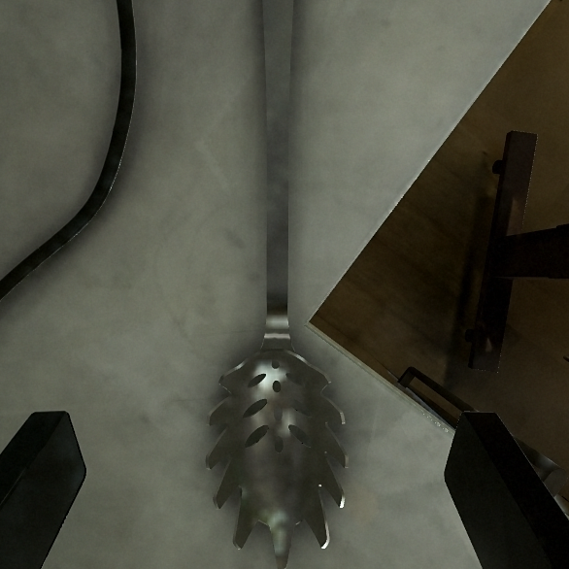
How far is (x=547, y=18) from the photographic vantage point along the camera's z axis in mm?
1106

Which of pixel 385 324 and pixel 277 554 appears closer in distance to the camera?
pixel 277 554

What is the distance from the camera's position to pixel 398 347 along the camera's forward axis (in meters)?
1.123

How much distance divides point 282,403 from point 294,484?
39 millimetres

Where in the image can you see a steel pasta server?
(265, 489)

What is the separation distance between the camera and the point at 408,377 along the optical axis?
611 mm

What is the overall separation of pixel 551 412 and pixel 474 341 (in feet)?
1.086

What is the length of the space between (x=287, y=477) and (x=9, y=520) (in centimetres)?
15.0

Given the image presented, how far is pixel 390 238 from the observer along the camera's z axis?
1.115 meters

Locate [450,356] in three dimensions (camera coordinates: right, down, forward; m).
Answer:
(0.471, 0.207, 1.126)

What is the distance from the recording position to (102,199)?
192 mm

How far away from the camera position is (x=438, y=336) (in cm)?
112.4

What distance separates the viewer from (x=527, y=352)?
1.129 metres

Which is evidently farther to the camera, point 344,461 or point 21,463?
point 344,461

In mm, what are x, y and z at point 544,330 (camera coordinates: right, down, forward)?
(736, 131, 1128)

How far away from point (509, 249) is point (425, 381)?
2.014 feet

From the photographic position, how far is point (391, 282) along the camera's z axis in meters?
1.118
